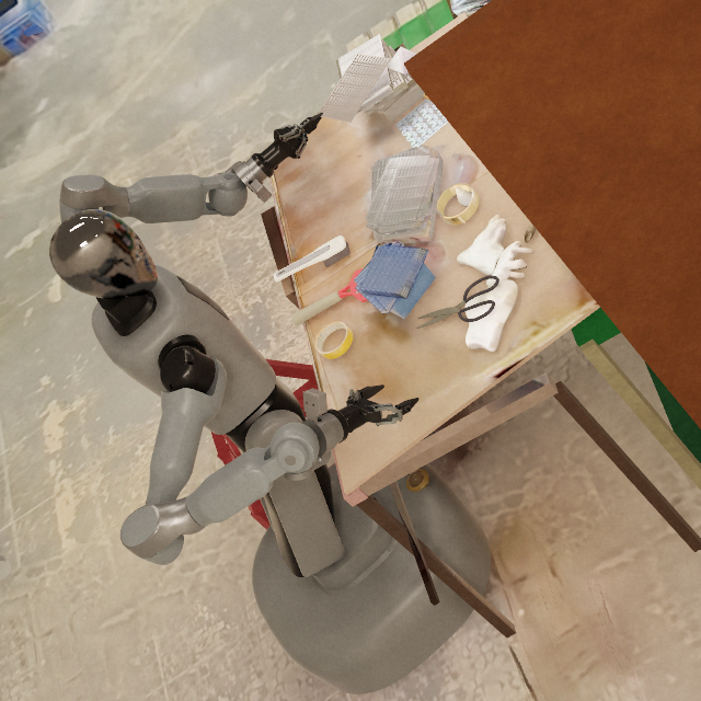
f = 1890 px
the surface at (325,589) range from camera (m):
4.56
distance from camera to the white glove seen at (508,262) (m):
4.06
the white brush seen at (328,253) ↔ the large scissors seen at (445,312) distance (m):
0.41
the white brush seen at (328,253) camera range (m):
4.40
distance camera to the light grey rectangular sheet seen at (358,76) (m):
4.53
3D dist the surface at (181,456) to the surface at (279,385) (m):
0.51
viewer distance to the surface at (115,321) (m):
3.96
